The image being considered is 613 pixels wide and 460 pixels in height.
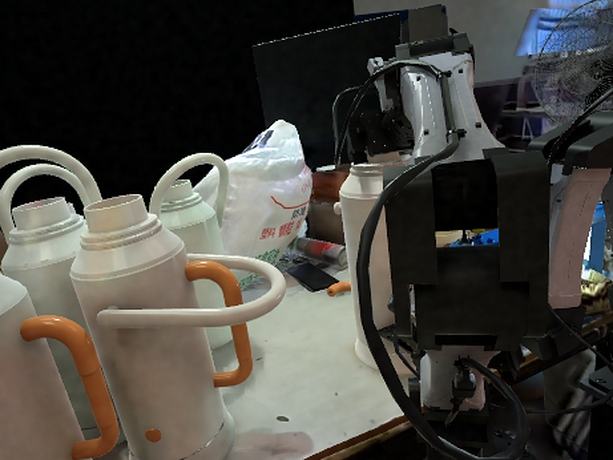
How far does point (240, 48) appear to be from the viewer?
6.335 ft

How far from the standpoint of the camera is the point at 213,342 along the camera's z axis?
86.4 centimetres

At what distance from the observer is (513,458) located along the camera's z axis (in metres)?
0.21

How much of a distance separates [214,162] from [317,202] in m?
0.58

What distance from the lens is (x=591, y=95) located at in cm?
184.2

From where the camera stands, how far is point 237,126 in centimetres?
200.8

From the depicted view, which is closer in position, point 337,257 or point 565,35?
point 337,257

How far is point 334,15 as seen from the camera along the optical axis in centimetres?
209.0

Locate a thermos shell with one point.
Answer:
(196,225)

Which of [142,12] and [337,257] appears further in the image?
[142,12]

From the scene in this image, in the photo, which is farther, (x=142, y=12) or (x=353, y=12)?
(x=353, y=12)

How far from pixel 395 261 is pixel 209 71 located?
186.5cm

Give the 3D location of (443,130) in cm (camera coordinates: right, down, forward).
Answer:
(9.5, -6.9, 29.5)

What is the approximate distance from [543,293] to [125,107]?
6.180 feet

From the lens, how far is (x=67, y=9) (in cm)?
161.0

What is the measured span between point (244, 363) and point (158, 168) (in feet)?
5.02

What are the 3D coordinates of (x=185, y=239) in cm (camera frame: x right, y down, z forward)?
(-23.7, 2.0, 79.0)

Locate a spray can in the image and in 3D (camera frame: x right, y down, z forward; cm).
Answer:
(302,243), at (-1.5, 4.3, 126.0)

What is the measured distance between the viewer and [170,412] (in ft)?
1.73
